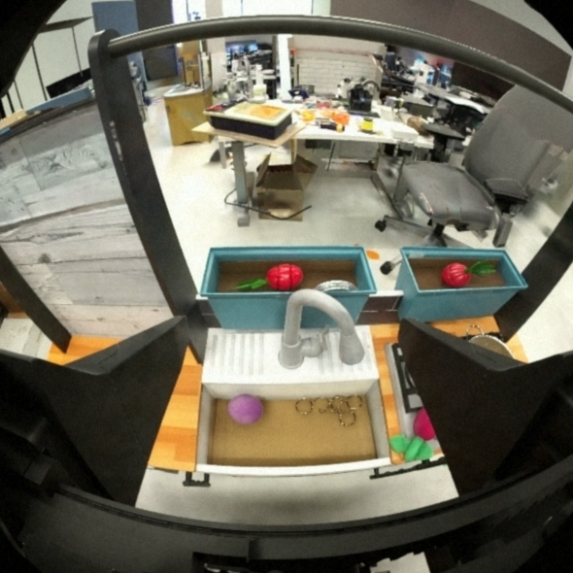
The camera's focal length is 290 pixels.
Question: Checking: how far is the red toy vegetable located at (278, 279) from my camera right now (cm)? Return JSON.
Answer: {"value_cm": 44.8}

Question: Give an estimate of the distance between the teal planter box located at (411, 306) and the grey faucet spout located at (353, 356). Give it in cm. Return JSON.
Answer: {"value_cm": 16.5}

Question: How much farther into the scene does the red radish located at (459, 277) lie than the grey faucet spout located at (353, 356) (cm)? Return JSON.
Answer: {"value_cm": 7.0}

